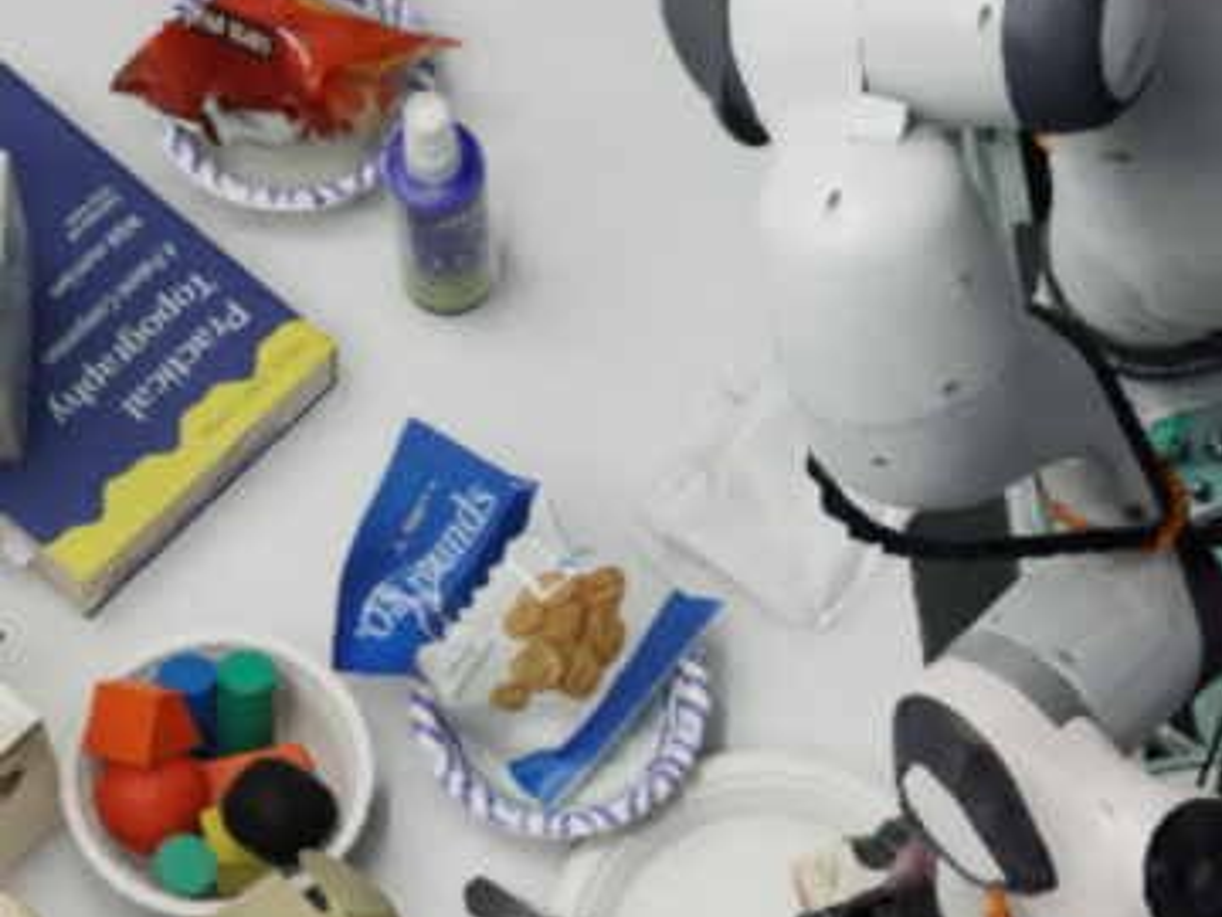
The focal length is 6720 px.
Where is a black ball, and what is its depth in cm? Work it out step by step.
Pixel: (266, 799)
Edge pixels: (241, 848), (315, 774)
Size in pixels = sqrt((315 - 241)^2 + (848 - 774)^2) = 105 px
Physical size: about 5.2 cm
Distance = focal length * physical size / size in pixels = 6720 * 5.2 / 105 = 332.8 cm
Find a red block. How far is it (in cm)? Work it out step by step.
Pixel: (154, 714)
Edge pixels: (91, 713), (200, 735)
Size in pixels = sqrt((200 - 91)^2 + (735 - 713)^2) = 111 px
Physical size: about 5.5 cm
Distance = focal length * physical size / size in pixels = 6720 * 5.5 / 111 = 333.0 cm
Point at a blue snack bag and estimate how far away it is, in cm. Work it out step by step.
Pixel: (531, 694)
Edge pixels: (356, 524), (638, 706)
Size in pixels = sqrt((638 - 356)^2 + (706 - 524)^2) = 336 px
Physical size: about 17.1 cm
Distance = focal length * physical size / size in pixels = 6720 * 17.1 / 336 = 342.0 cm
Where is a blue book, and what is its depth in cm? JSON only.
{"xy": [110, 443], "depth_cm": 344.0}
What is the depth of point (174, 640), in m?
3.389
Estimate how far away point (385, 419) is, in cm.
350.3
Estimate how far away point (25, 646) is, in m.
3.448
